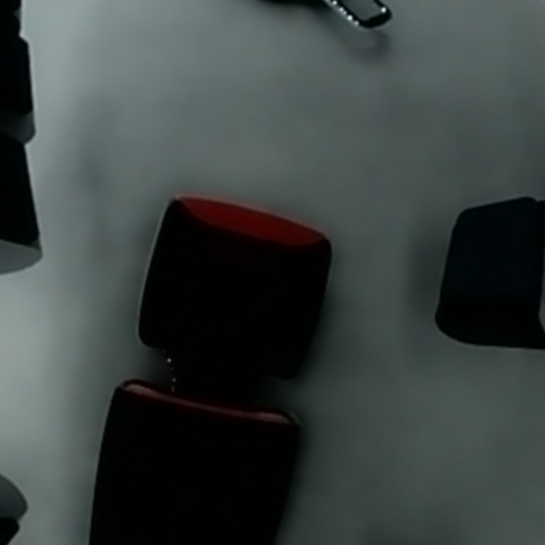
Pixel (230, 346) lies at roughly 4.7in from the camera.
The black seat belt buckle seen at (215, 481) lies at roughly 4.1in from the camera.
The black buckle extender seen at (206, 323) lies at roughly 4.6in from the camera.
